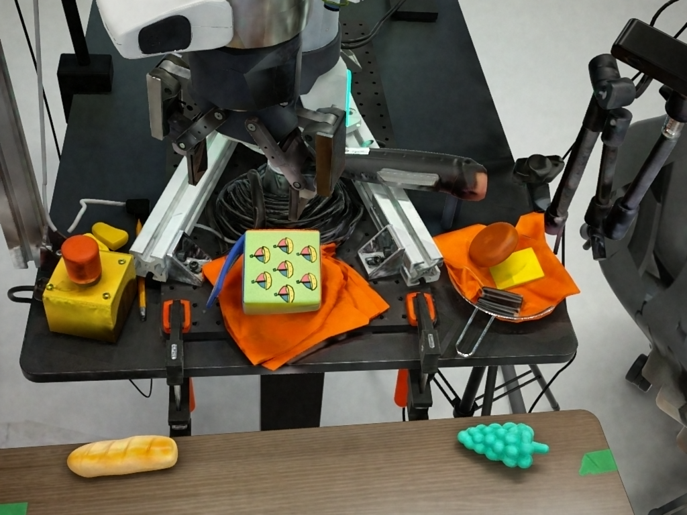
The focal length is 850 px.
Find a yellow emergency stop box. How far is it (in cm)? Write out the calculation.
Position in the image: (83, 300)
Edges: (67, 333), (101, 249)
Size in the image = sqrt((101 - 67)^2 + (333 - 249)^2) = 91 px
True size: about 9.6 cm
Depth = focal length * true size / size in the image = 850 * 9.6 / 91 = 89.7 cm
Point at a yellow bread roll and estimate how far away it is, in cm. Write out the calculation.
Position in the image: (134, 447)
Edges: (67, 463), (177, 448)
Size in the image = sqrt((177 - 67)^2 + (463 - 448)^2) = 111 px
True size: about 10.0 cm
Depth = focal length * true size / size in the image = 850 * 10.0 / 111 = 76.6 cm
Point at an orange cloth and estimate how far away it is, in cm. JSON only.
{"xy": [546, 286], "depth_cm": 96.7}
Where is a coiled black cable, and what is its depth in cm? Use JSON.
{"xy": [243, 190], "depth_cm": 98.8}
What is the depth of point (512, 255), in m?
0.994
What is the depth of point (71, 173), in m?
1.066
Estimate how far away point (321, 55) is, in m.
0.954
